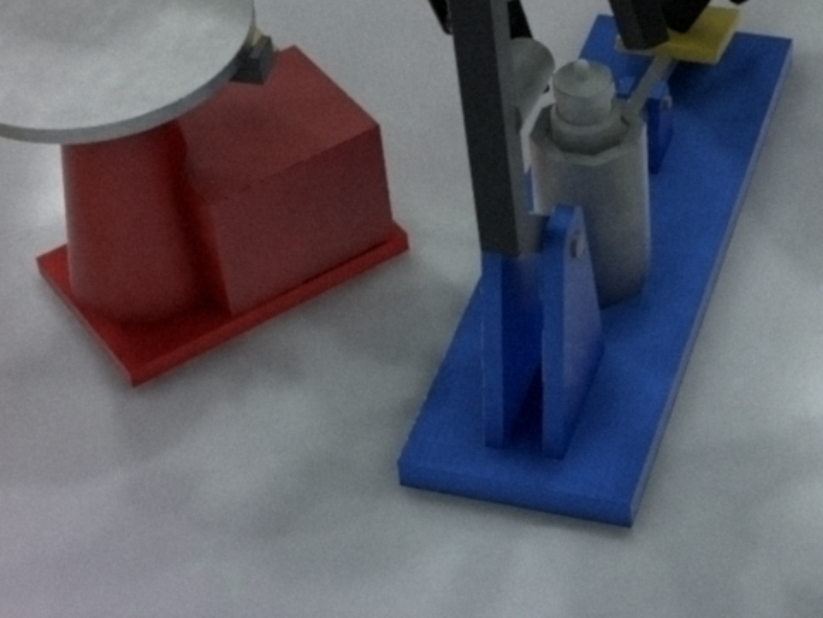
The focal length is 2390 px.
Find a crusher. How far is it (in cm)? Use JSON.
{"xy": [638, 224], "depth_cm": 78.0}
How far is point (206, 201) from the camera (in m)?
0.778
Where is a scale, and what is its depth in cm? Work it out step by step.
Position in the image: (251, 190)
Opposite edges: (48, 284), (373, 118)
Span in pixels = √((373 − 48)² + (284 − 118)²) = 365 px
True span ≈ 13.0 cm
Distance from the camera = focal length × true span / span in pixels = 2390 × 13.0 / 365 = 85.1 cm
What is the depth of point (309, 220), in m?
0.807
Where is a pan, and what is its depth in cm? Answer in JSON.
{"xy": [80, 48], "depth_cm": 75.2}
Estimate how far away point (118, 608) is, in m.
0.729
